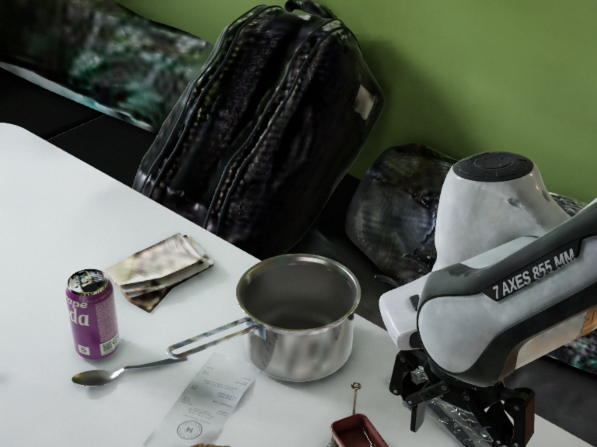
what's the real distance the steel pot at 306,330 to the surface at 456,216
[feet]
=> Approximately 1.6 ft
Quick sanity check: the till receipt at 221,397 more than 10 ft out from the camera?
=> No
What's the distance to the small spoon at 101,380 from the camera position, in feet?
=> Approximately 4.4 ft
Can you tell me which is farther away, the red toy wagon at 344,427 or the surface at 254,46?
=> The surface at 254,46
